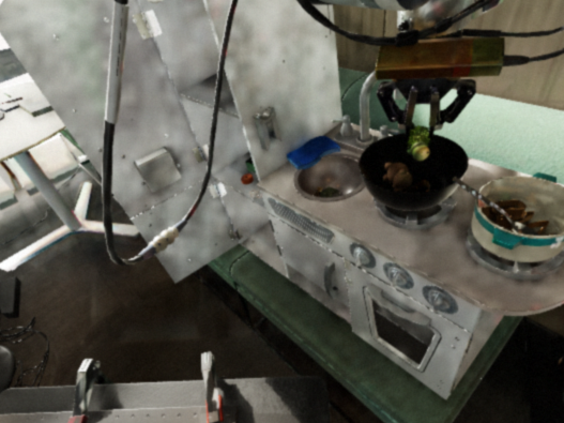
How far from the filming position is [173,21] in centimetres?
77.8

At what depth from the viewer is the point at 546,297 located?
18.12 inches

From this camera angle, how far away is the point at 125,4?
0.156 m

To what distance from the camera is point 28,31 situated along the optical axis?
2.156ft

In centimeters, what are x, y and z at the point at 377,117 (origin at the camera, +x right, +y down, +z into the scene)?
(30.6, -29.2, 112.9)

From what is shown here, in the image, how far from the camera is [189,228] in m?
1.055

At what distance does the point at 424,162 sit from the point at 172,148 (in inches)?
23.94

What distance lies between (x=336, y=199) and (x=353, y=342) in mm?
430

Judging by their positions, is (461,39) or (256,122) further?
(256,122)

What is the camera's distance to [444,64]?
0.400 m

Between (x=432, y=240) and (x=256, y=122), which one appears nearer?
(x=432, y=240)

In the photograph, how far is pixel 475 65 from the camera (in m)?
0.390

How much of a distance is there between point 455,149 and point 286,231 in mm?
396

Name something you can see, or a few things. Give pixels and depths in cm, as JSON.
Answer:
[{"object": "white pot", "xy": [557, 202], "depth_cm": 49.8}, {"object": "sink basin", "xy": [311, 178], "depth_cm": 80.9}]

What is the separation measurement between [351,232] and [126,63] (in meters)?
0.596

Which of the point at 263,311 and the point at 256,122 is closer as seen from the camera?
the point at 256,122

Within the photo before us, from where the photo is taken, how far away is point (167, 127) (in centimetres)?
87.8

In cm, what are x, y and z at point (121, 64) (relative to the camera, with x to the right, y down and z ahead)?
(-7.5, -6.7, 16.8)
